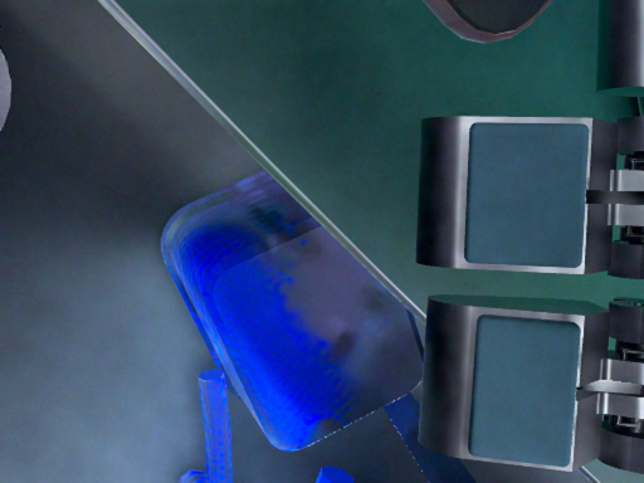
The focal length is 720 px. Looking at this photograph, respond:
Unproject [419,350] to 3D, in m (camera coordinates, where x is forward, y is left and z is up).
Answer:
(0.951, -0.128, -0.143)

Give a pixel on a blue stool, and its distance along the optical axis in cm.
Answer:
(211,398), 98.8 cm

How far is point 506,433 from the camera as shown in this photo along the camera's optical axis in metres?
0.111

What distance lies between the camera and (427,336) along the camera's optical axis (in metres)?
0.120

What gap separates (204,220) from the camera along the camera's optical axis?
911mm

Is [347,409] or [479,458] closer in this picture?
[479,458]

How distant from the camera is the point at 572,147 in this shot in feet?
0.361

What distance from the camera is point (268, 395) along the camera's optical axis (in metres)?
0.896

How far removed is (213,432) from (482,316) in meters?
0.943

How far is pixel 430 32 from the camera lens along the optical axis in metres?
0.164

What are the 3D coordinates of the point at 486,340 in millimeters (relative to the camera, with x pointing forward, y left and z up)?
(111, -25, -15)

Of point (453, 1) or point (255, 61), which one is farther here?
point (255, 61)

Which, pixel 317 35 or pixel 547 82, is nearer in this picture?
pixel 317 35

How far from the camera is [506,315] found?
11.2 cm

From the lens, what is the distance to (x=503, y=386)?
0.363ft

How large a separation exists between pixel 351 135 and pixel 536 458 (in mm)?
85

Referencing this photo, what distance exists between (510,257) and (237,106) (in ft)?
0.233

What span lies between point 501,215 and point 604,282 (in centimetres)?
11.4
